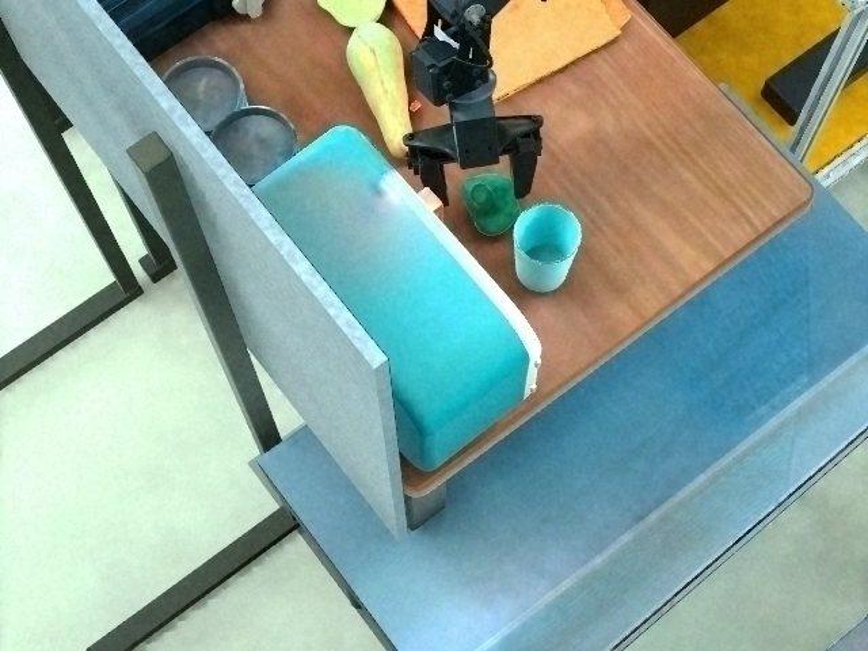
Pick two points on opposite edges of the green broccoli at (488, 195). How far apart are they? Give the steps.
Actual span ≈ 4.8 cm
Endpoints: (482, 174), (501, 233)
Span in the image = √((501 − 482)² + (233 − 174)²) = 62 px
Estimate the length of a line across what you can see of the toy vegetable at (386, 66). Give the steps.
Actual span ≈ 4.0 cm
Endpoints: (358, 81), (402, 59)
Span in the image = √((402 − 358)² + (81 − 59)²) = 49 px
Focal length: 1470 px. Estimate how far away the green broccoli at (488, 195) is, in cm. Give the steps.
Distance = focal length × actual span ÷ span in the image = 1470 × 4.8 ÷ 62 = 113.8 cm
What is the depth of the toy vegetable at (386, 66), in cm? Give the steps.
Distance = focal length × actual span ÷ span in the image = 1470 × 4.0 ÷ 49 = 120.0 cm
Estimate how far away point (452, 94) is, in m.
1.011
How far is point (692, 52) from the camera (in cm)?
181.3
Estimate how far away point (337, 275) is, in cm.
98.4
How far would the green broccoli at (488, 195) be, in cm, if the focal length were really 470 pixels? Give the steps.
Distance = focal length × actual span ÷ span in the image = 470 × 4.8 ÷ 62 = 36.4 cm
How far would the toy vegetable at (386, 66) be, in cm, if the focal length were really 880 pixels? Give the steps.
Distance = focal length × actual span ÷ span in the image = 880 × 4.0 ÷ 49 = 71.8 cm
